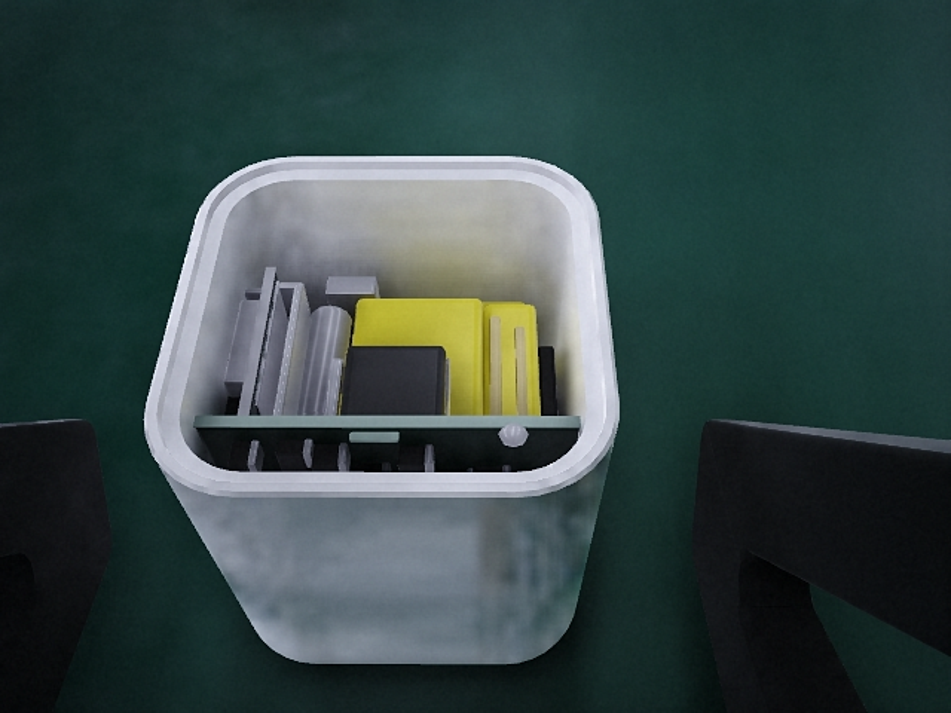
### Within 50 mm, is the end effector aimed at pixel (908, 223)? Yes or no?
No

### to point at pixel (470, 306) how must the gripper move in left right and up down
Right 7 mm / up 16 mm

### gripper pushed 130 mm where it points... still short of pixel (448, 122)? Yes or no?
No

